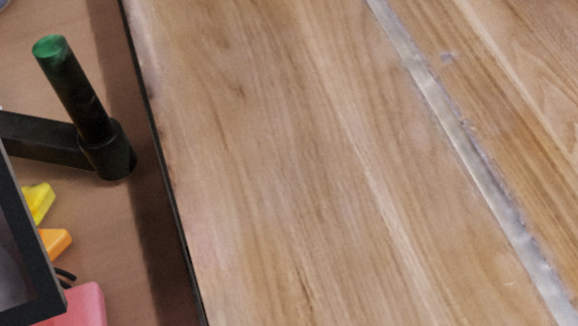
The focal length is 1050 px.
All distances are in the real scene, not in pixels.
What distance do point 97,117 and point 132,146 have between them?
0.111 m

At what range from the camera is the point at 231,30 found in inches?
45.35

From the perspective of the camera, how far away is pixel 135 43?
117.0 cm

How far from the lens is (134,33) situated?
3.876 feet

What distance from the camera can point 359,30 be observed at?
43.71 inches

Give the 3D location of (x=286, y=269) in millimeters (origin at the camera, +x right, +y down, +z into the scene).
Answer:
(-2, 92, 917)

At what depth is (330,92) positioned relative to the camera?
1.055 metres

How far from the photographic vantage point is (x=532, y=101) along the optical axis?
0.990 m

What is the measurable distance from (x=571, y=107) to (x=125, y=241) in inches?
19.10

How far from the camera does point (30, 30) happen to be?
55.99 inches

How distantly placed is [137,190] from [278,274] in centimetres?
31.8

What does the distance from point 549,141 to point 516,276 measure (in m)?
0.155

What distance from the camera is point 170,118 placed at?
3.531ft

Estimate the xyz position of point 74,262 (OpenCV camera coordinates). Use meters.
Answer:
(-0.222, 0.103, 1.133)

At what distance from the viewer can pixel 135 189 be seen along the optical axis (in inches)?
46.69

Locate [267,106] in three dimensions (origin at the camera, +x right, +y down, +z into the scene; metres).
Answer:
(-0.021, -0.056, 1.060)

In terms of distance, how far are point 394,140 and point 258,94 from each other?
0.529ft

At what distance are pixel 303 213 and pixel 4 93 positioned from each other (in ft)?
1.796
